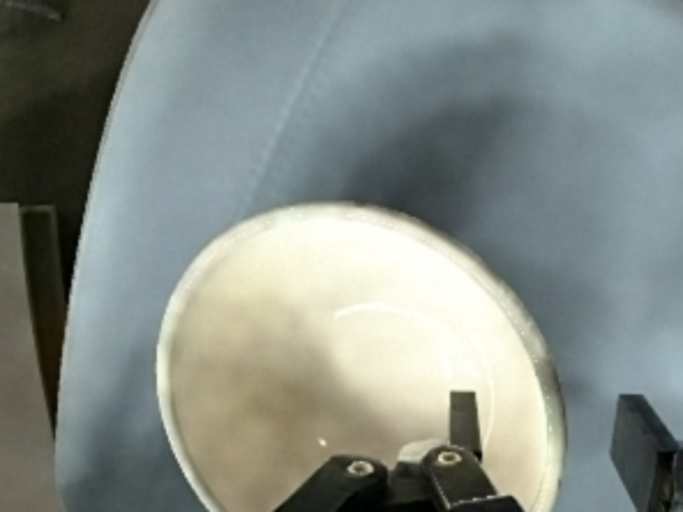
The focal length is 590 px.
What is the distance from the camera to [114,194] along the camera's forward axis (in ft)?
0.72

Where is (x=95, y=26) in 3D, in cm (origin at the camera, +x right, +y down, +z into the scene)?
(-52.7, -48.1, 110.7)

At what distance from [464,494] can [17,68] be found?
1482 millimetres

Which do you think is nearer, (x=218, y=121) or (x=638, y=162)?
(x=638, y=162)

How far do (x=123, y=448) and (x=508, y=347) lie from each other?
198 millimetres

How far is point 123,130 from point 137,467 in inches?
6.50

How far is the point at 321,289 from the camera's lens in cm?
21.1

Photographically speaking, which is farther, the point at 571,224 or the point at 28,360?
the point at 28,360

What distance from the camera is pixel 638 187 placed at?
0.17 meters

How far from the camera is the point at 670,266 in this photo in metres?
0.17

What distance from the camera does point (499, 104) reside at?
190mm

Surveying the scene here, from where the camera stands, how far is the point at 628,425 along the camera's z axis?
13.8cm

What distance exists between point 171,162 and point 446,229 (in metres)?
0.10

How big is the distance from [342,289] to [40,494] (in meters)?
1.14

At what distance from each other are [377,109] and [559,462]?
0.431 ft

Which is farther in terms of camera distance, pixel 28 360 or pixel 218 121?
pixel 28 360

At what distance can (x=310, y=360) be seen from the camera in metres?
0.22

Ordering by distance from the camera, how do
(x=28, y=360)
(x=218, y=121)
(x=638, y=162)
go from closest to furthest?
(x=638, y=162) < (x=218, y=121) < (x=28, y=360)

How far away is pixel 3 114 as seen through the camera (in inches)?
49.71

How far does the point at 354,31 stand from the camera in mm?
198

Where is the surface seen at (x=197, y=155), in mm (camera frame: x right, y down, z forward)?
(-54, -37, 214)

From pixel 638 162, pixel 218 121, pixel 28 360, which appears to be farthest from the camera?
pixel 28 360

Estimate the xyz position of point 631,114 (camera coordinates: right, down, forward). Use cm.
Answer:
(9.4, -4.9, 17.4)
